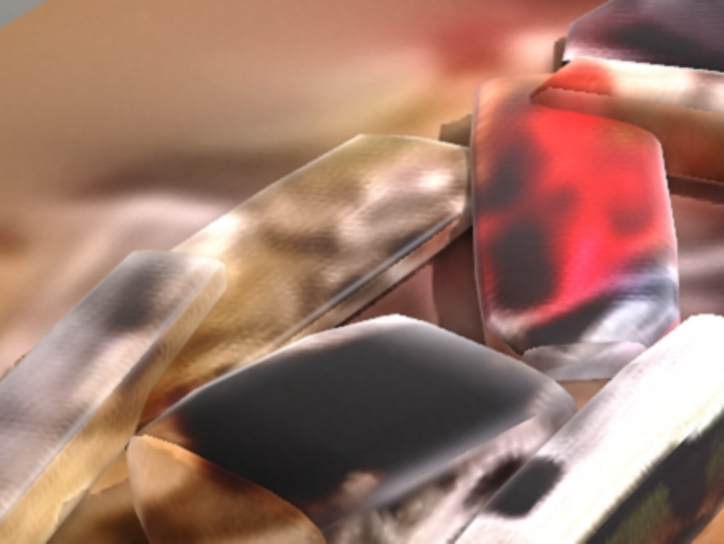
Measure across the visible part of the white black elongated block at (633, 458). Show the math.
Physical size: about 3.6 cm
Opposite edges: (582, 407), (704, 529)
Size in the image = sqrt((704 - 582)^2 + (529 - 407)^2) = 173 px
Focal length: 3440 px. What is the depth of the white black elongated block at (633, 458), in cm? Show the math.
Distance from the camera = focal length * physical size / size in the image = 3440 * 3.6 / 173 = 71.6 cm
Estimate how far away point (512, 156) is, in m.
0.843
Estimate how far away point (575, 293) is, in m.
0.775
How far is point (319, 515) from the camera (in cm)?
67.1
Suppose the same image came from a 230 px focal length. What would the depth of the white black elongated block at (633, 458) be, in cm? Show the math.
Distance from the camera = focal length * physical size / size in the image = 230 * 3.6 / 173 = 4.8 cm
